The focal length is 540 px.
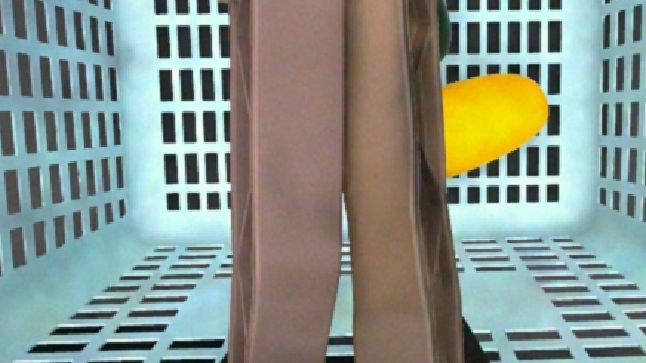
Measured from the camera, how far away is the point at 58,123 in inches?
12.50

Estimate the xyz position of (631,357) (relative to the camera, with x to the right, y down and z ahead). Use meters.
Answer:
(0.133, 0.076, 0.221)

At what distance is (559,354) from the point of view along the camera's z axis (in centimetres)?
40.6

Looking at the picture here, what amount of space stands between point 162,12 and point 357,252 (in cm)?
36.3

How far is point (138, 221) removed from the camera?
0.40 metres

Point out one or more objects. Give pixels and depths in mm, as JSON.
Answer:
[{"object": "light blue basket", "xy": [340, 169], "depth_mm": 72}]

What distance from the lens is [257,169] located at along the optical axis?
6.8 centimetres

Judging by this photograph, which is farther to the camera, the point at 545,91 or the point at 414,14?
the point at 545,91

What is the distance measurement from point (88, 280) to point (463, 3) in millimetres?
294

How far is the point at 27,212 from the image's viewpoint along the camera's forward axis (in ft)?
0.96

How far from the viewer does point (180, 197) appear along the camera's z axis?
39.6 centimetres

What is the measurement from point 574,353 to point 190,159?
28.9 centimetres

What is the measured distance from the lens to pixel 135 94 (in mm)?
387

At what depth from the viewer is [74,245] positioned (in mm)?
331

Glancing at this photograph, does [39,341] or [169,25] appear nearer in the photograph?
[39,341]

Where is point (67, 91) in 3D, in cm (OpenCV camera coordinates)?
(-18.1, -6.4, 40.9)

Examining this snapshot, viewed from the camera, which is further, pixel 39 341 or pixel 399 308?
pixel 39 341

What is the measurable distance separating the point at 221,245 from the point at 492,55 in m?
0.23
